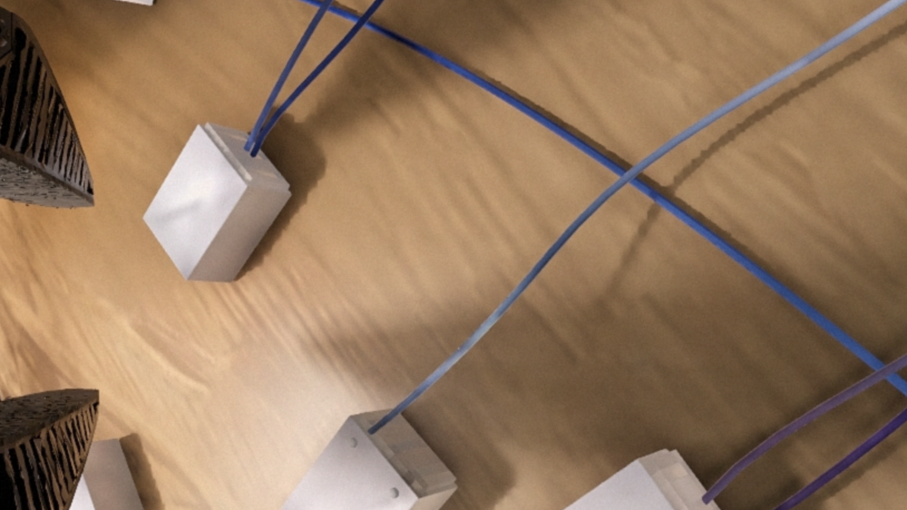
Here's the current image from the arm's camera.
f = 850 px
Which way to pixel (223, 193) from the tool tip, left or right?
A. right B. left
Answer: A
Which way to pixel (323, 364) from the tool tip, left or right?
A. left B. right
Answer: B
Which way to pixel (309, 154) from the tool tip, left or right?
A. right B. left
Answer: A
which way in the cam pic up or down so the jaws face pixel (223, 193)
A. down B. up
Answer: B
